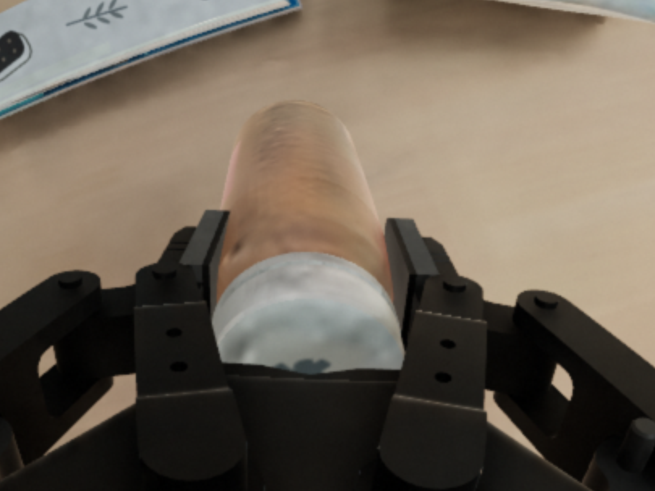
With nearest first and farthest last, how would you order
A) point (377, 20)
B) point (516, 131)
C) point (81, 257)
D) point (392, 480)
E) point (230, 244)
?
1. point (392, 480)
2. point (230, 244)
3. point (377, 20)
4. point (516, 131)
5. point (81, 257)

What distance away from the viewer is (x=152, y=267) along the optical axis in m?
0.11

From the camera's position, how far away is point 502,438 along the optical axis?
0.08 m

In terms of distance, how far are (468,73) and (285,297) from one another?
0.28 m

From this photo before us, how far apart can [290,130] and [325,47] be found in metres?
0.16

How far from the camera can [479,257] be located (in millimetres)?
384

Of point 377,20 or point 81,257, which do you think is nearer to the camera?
point 377,20

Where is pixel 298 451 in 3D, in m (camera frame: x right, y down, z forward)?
(-0.004, 0.026, 0.072)

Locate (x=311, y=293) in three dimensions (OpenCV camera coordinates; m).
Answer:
(-0.003, 0.009, 0.105)

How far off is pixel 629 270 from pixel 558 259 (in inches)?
2.39

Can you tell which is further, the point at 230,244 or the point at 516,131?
the point at 516,131

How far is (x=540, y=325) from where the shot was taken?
0.341ft

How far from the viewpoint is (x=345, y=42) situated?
33.4 centimetres

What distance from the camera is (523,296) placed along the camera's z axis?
114mm

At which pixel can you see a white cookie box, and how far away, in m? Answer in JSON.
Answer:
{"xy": [71, 31], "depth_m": 0.245}

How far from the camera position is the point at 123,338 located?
0.11m

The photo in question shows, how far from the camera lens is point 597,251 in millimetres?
382

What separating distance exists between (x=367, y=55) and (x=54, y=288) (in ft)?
0.90
